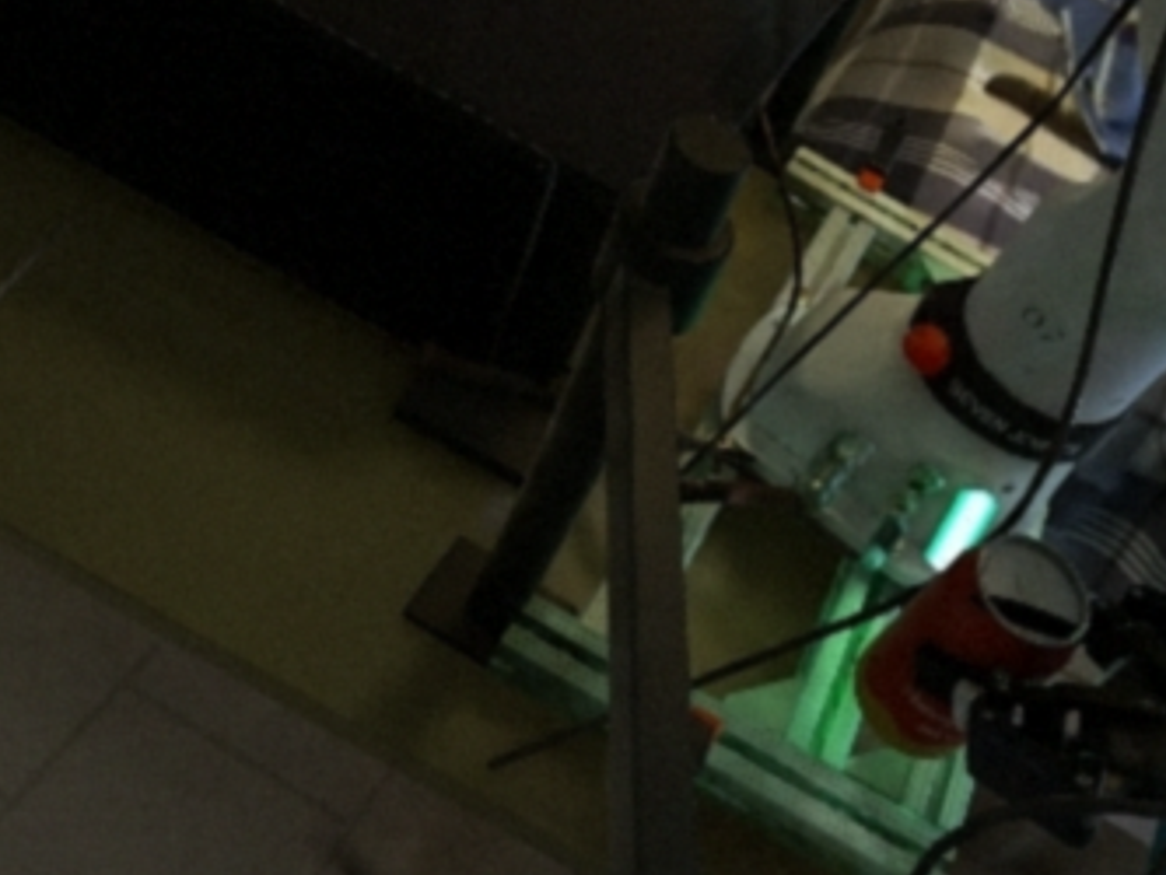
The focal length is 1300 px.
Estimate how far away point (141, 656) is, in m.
1.450
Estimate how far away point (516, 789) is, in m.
0.680
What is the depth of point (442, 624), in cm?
71.0
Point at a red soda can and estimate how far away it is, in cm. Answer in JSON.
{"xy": [1031, 635], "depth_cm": 53.5}
